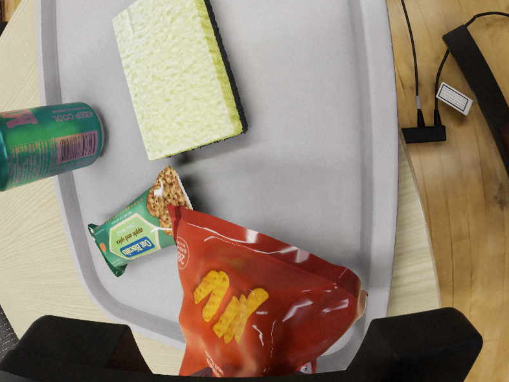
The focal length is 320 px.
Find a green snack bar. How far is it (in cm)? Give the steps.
Pixel: (147, 227)
Edges: (130, 203), (163, 248)
Apparent span = sqrt((163 - 130)^2 + (248 - 203)^2) = 56 px
True span ≈ 4.2 cm
Depth = focal length * true span / apparent span = 320 * 4.2 / 56 = 24.0 cm
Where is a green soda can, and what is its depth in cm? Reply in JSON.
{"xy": [79, 141], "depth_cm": 22.7}
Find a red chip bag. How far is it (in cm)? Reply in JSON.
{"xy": [300, 299], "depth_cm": 12.2}
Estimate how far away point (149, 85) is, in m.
0.196
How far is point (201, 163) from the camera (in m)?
0.217
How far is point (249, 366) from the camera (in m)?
0.121
